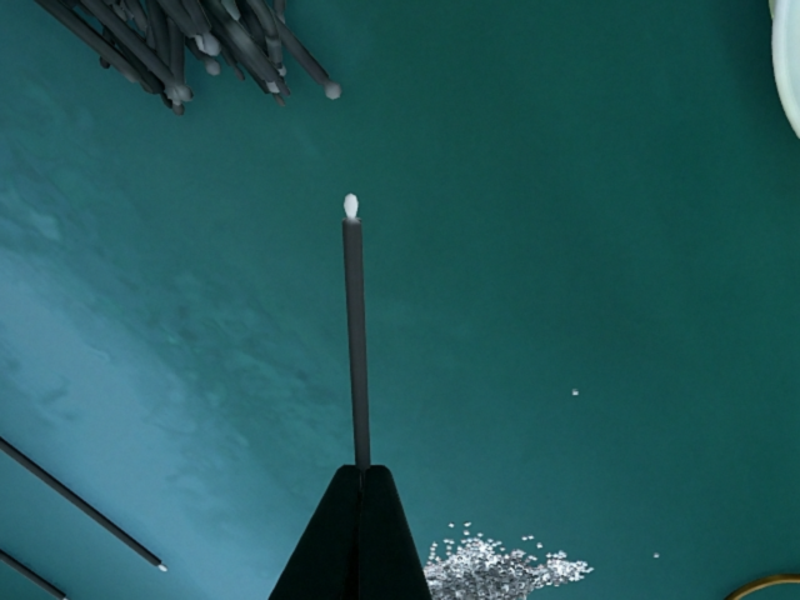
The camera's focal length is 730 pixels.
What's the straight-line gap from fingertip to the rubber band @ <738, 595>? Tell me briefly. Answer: 12.7 centimeters, roughly.
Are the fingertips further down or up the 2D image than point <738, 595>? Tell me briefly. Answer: The fingertips are further up in the 2D image.
